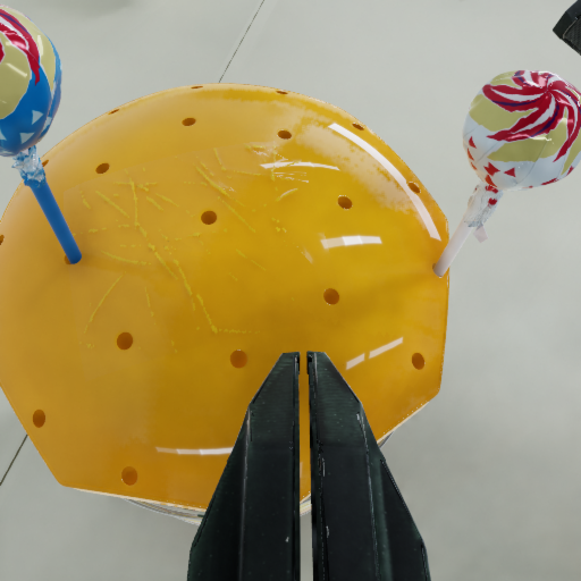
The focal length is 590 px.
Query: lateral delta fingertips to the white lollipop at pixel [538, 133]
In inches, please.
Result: 1.8 inches right to line up with the white lollipop at pixel [538, 133].
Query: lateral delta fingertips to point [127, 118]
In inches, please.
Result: 2.2 inches left to line up with point [127, 118].
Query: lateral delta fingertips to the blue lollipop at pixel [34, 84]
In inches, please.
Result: 1.7 inches left to line up with the blue lollipop at pixel [34, 84].
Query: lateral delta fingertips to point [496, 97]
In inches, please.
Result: 1.5 inches right to line up with point [496, 97].
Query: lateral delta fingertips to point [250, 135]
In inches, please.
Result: 0.6 inches left to line up with point [250, 135].
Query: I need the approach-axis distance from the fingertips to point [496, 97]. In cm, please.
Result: Around 3.5 centimetres forward.
